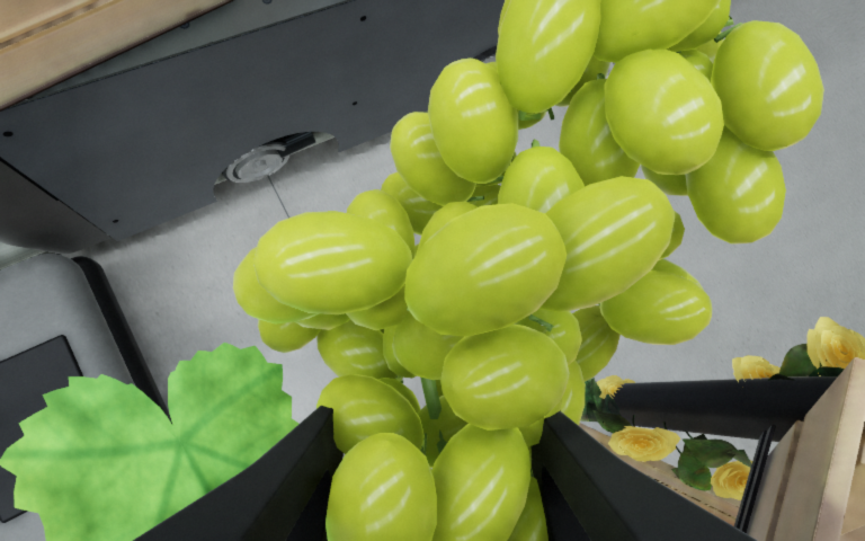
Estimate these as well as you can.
Prompt: You're looking through the wrist camera. How would you move to aim straight at the yellow flower garland near 710,450?
Response: 19.2 cm right, 18.1 cm down.

Prompt: how far till the fingertips are even with the yellow flower garland near 710,450
Response: 17.7 cm.

